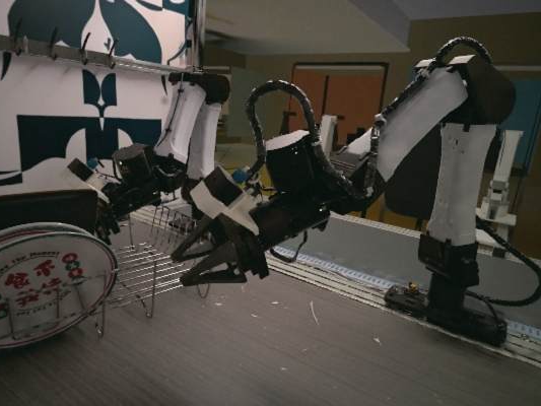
Determine whether the spot at pixel 421,218 or the spot at pixel 257,326 is closer to the camera.
Answer: The spot at pixel 257,326 sits closer.
Kindly provide the distance between the spot at pixel 257,326 and the spot at pixel 152,328.
Answer: That's roughly 16.8 cm.
Depth order question: does the spot at pixel 152,328 come after the spot at pixel 205,399 going away from the camera? (Y/N)
Answer: Y
Is the camera closer to the spot at pixel 415,389 than to the spot at pixel 230,190? (Y/N)
Answer: N
